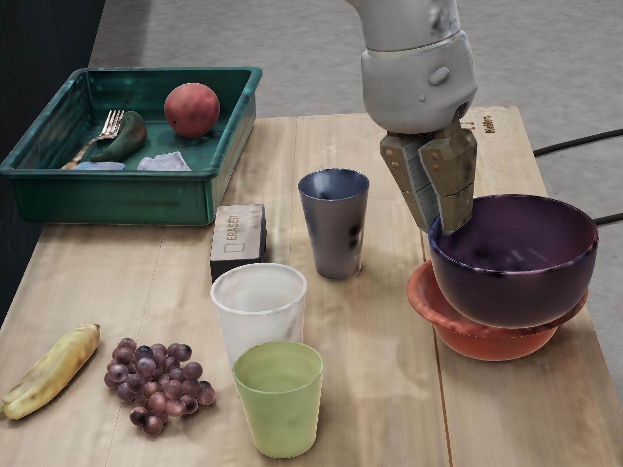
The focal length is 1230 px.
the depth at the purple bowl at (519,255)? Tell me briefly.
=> Close to 1113 mm.
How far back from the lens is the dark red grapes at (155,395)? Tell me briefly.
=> 1092 mm.
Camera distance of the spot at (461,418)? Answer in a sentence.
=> It's 1090 mm away.
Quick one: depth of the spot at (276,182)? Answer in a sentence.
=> Its depth is about 1526 mm.
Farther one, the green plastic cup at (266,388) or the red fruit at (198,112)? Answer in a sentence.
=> That's the red fruit.
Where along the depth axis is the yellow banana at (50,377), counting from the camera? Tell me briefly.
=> Around 1140 mm.
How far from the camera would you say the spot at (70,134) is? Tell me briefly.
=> About 1638 mm.
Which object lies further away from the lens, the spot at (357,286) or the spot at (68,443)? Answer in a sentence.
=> The spot at (357,286) is farther.
